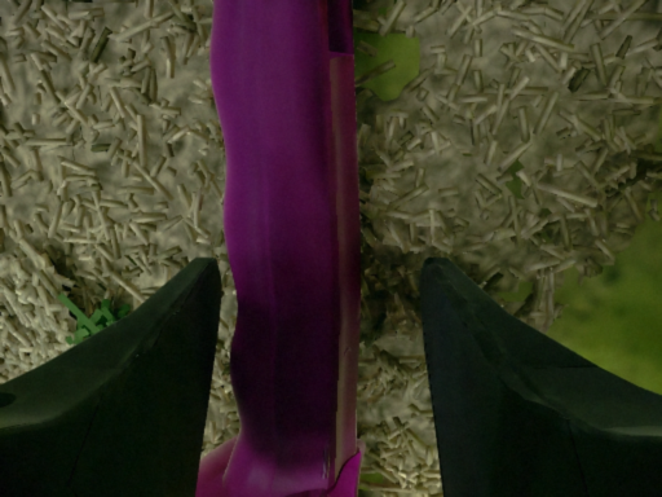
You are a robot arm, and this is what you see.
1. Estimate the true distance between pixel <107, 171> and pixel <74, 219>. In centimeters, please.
1.7
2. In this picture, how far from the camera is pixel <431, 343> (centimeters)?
14.0
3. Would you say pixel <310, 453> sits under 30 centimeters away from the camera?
yes
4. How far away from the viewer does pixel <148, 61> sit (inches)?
5.7
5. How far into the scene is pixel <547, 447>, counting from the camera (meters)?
0.076
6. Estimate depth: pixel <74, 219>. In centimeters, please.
16.9
